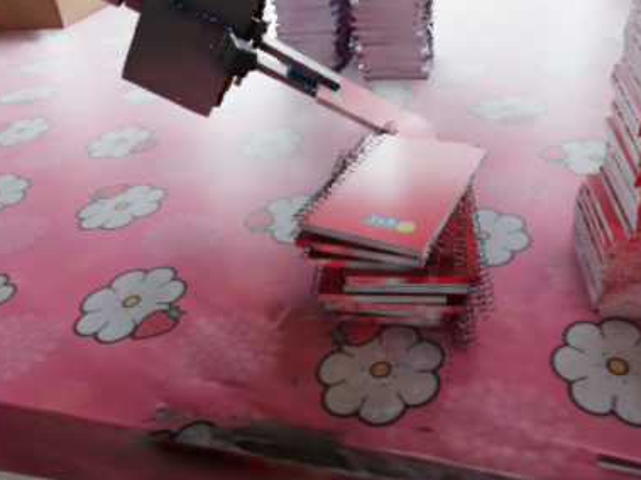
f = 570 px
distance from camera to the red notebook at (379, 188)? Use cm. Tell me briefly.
The red notebook at (379, 188) sits about 36.6 centimeters away.
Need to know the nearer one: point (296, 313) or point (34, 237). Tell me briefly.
It looks like point (296, 313) is nearer.
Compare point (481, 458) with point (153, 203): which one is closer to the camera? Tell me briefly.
Point (481, 458).
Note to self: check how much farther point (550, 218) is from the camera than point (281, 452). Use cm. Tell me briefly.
Point (550, 218) is 14.9 centimeters farther back.
